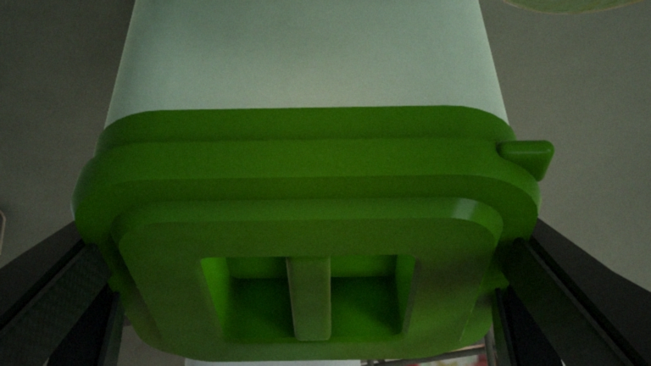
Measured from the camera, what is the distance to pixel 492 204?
0.110 meters

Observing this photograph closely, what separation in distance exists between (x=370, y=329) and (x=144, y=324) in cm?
4.3

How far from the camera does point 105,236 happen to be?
116 millimetres

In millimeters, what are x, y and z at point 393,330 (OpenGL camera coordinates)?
(13, -29, -146)

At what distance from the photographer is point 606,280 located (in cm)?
10.3

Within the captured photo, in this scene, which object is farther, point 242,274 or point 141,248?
point 242,274

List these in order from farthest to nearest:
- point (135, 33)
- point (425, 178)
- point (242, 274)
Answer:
point (242, 274) → point (135, 33) → point (425, 178)

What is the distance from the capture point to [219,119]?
0.111 m

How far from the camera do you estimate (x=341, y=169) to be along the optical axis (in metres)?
0.104

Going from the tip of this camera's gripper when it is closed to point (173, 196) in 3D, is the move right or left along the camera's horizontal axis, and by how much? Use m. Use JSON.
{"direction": "left", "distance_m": 0.019}

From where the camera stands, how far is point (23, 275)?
0.106 meters

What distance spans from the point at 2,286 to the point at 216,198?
3.1 centimetres

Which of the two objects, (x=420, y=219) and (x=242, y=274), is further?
(x=242, y=274)

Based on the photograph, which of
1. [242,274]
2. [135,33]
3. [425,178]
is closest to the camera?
[425,178]

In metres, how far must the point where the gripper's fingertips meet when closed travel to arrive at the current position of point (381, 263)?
0.016

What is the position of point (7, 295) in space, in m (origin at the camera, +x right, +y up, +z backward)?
(-0.042, -0.015, -0.099)

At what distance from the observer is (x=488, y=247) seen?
0.115m

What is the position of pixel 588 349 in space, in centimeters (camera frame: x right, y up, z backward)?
(3.2, -2.0, -9.0)

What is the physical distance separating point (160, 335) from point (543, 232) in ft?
0.251

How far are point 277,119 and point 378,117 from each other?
0.015 m

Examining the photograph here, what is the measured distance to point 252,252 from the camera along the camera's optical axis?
0.115 metres

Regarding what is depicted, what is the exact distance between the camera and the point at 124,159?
0.105 meters

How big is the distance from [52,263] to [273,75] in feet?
0.141

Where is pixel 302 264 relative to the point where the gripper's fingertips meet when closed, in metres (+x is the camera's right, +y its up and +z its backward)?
(-0.001, -0.002, 0.023)

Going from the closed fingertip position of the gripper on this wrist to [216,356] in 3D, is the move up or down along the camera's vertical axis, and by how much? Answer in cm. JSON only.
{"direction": "down", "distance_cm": 2.4}

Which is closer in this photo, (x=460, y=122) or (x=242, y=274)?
(x=460, y=122)

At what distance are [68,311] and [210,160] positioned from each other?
1.17 inches
